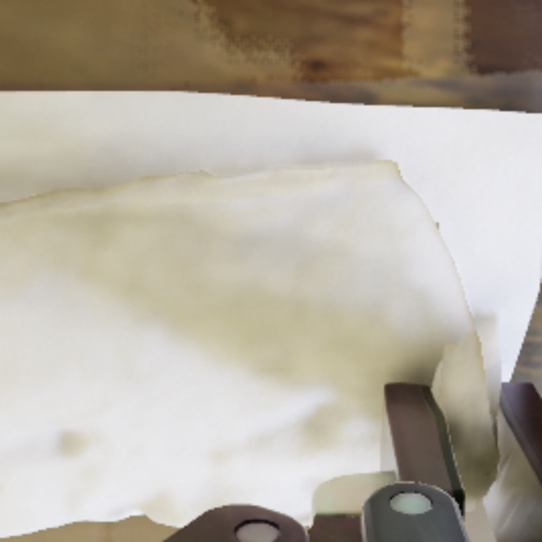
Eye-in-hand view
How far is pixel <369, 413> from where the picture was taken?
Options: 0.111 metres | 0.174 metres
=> 0.174 metres
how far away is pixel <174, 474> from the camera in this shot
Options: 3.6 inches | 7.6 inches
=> 7.6 inches
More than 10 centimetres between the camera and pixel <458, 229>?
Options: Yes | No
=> Yes
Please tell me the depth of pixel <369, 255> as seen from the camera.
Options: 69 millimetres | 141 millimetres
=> 141 millimetres
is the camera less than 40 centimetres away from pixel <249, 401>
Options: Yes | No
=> Yes
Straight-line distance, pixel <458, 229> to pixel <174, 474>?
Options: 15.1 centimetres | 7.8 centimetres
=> 7.8 centimetres
